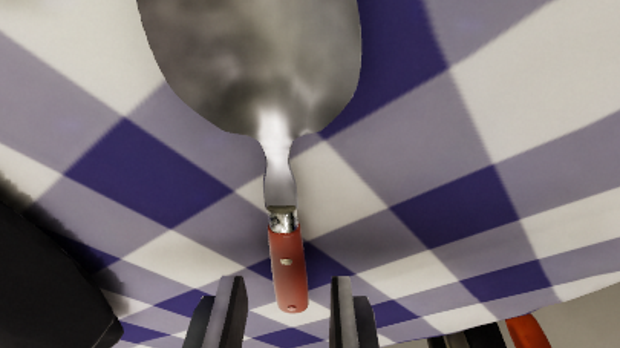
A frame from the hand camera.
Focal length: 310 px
How far apart are the fingertips and the spot at (267, 52)? Answer: About 82 mm
How far are the pincers' tips from the spot at (355, 196)? Answer: About 42 mm
